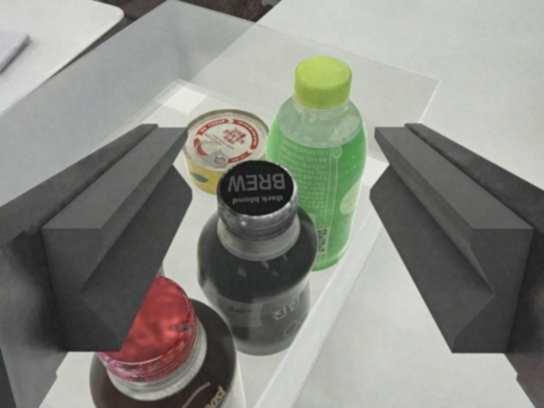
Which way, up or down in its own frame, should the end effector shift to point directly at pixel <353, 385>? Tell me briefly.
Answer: You'd move down.
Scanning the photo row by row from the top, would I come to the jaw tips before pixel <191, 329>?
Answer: Yes.
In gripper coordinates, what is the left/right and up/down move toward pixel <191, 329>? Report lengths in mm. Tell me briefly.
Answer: You'd move 33 millimeters left and 73 millimeters down.
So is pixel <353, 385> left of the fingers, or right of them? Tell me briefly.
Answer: My answer: right.
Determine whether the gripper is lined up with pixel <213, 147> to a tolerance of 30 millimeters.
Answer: No.
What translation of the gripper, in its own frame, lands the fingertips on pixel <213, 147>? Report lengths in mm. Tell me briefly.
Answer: Shift 53 millimeters left, 61 millimeters down and 252 millimeters forward.
